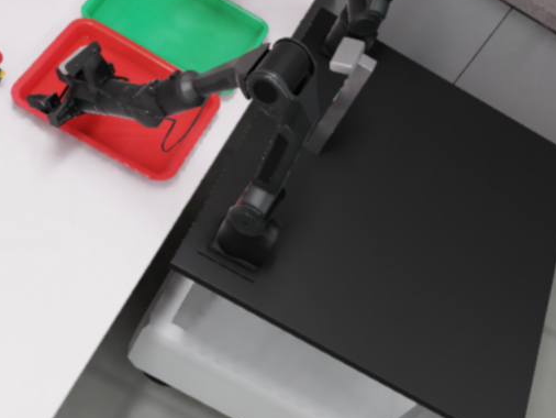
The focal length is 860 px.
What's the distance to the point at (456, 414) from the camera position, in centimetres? 149 centimetres
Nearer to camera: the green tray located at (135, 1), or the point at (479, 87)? the green tray located at (135, 1)
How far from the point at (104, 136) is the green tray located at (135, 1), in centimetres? 35 centimetres
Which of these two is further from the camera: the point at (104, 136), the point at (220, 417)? the point at (220, 417)
